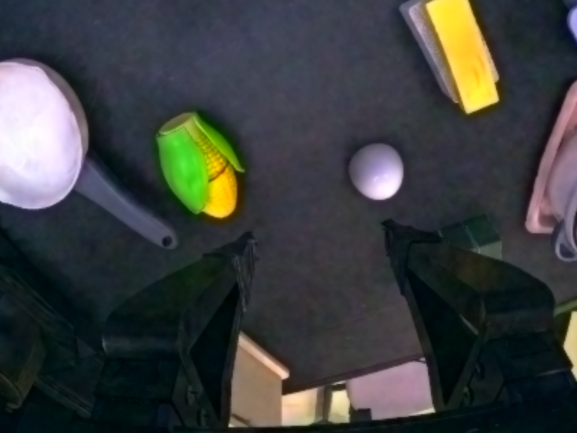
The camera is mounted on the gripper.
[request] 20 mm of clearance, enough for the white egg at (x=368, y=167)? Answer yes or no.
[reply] No.
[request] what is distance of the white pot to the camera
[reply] ~239 mm.
